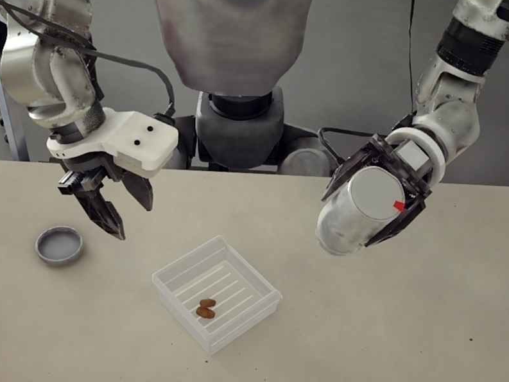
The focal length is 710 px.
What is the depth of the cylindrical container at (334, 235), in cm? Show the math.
Actual size ≈ 5.0 cm
Opposite edges: (338, 192), (378, 232)
Apparent size = √((378 − 338)² + (232 − 192)²) = 57 px
Depth = focal length × actual size ÷ apparent size = 710 × 5.0 ÷ 57 = 62.3 cm
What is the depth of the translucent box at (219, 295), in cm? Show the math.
Actual size ≈ 10.2 cm
Opposite edges: (189, 252), (244, 331)
Apparent size = √((244 − 189)² + (331 − 252)²) = 96 px
Depth = focal length × actual size ÷ apparent size = 710 × 10.2 ÷ 96 = 75.4 cm
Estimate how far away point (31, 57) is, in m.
0.570
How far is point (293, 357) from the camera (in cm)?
72.1
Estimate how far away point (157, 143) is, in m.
0.602
